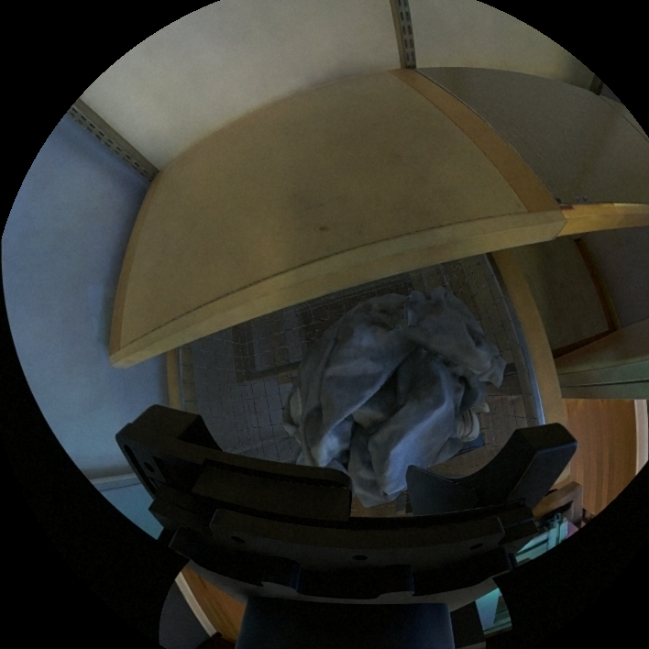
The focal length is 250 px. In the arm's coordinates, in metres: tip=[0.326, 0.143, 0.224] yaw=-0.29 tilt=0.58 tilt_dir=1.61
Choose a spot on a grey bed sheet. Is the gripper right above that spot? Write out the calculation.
Grey bed sheet: at (398, 412)
Going straight down, the gripper lands at: (376, 433)
Error right in the image ≈ 0.024 m
Error up in the image ≈ 0.028 m
Image right, in the arm's axes = (cos(yaw), sin(yaw)) = (cos(-0.29), sin(-0.29)) = (0.958, -0.286)
Image up, in the arm's axes = (-sin(yaw), cos(yaw)) = (0.286, 0.958)
Move = error right × image right + error up × image up = 0.024 × (0.958, -0.286) + 0.028 × (0.286, 0.958) = (0.031, 0.020) m
Target = tip + move = (0.326, 0.143) + (0.031, 0.020) = (0.357, 0.163) m
Length of the move = √(0.031² + 0.020²) = 0.037 m
Lined up (within 0.02 m)? 0.037 ≥ 0.02, so no
